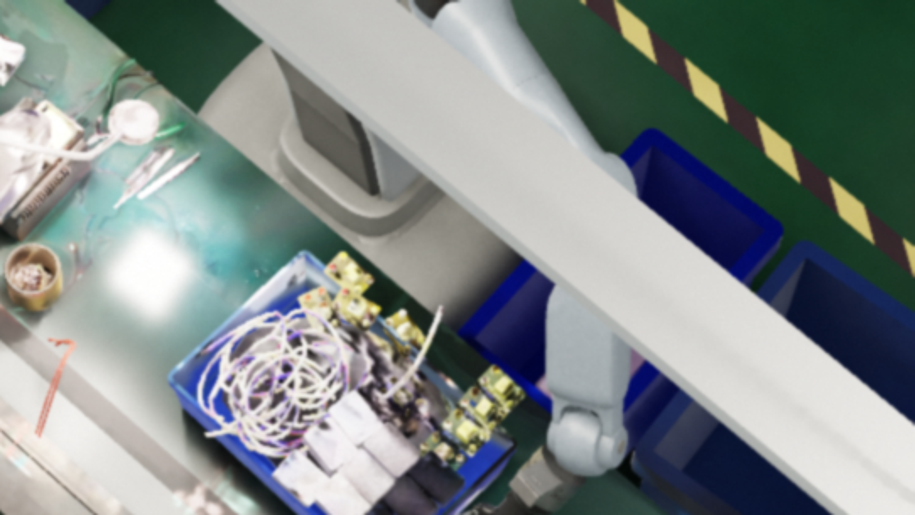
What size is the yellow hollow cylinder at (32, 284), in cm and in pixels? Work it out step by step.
True span ≈ 9.4 cm
Edge pixels: (32, 243), (32, 310)
Span in the image = 310 - 243 = 67 px
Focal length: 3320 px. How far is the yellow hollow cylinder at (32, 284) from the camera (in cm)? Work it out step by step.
Depth = focal length * true span / span in the image = 3320 * 9.4 / 67 = 465.8 cm
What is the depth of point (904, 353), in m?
5.108
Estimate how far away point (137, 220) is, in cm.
471.6
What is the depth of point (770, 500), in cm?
533.8
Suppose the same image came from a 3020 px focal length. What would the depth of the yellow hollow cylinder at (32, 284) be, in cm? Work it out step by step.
Depth = focal length * true span / span in the image = 3020 * 9.4 / 67 = 423.7 cm
